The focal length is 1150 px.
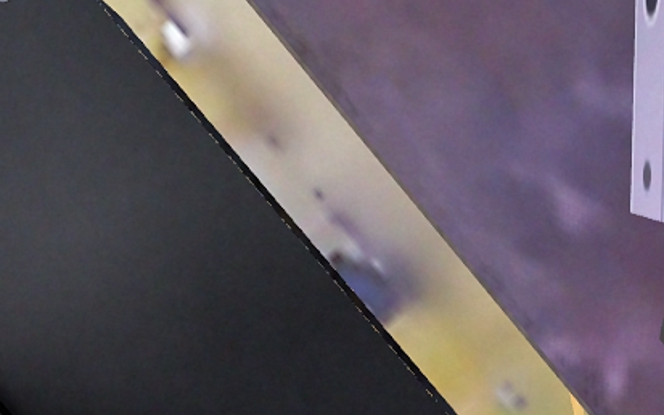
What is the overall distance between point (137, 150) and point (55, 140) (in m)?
0.04

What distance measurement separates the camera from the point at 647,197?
0.644 ft

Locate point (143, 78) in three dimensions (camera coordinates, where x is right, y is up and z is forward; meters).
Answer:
(-0.094, 0.065, 0.572)

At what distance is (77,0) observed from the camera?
1.861ft

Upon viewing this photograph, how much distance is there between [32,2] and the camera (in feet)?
1.86

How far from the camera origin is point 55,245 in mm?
576

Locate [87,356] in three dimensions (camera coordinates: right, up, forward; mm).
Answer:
(-124, -76, 581)

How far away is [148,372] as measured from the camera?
584 mm

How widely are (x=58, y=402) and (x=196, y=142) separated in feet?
0.49

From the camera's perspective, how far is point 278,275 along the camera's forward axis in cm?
58.4

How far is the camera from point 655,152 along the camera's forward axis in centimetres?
19.2

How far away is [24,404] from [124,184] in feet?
0.41

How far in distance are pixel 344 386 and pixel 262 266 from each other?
0.07 meters

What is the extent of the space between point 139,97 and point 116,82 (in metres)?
0.01

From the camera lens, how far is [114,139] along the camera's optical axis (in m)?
0.57

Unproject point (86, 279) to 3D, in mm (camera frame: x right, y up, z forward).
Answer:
(-125, -36, 578)

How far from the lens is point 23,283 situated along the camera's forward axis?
0.58 m
